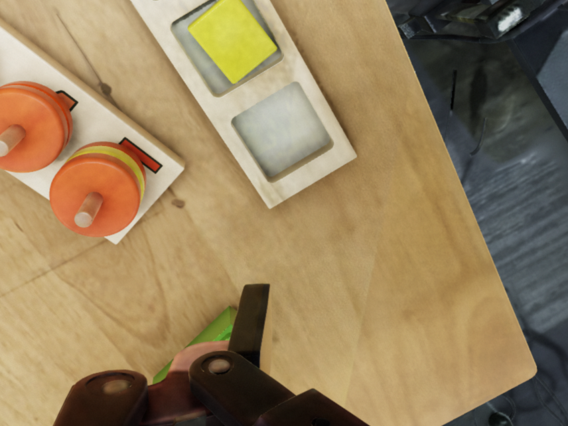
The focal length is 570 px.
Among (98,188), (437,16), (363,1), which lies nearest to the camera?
(98,188)

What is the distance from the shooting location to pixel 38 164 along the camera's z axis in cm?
25.2

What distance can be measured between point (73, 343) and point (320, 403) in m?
0.27

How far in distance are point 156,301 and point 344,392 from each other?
134 mm

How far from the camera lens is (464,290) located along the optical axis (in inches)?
13.66

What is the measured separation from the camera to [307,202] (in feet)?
1.02

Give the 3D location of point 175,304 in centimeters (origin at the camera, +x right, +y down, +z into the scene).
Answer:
(-6.0, 5.1, 32.5)

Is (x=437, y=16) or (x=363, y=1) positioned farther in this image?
(x=437, y=16)

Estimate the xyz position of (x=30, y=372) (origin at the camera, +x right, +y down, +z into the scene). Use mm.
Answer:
(-140, 88, 330)

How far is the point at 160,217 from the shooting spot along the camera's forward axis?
30.4 cm

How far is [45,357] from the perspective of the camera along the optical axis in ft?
1.07

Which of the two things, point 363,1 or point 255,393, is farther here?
point 363,1

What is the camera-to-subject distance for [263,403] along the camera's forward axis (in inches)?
3.96

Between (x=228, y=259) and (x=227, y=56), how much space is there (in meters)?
0.12

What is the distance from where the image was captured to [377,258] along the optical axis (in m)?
0.33

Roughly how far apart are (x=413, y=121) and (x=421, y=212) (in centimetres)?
5.5

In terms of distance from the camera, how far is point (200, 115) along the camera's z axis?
0.28 m
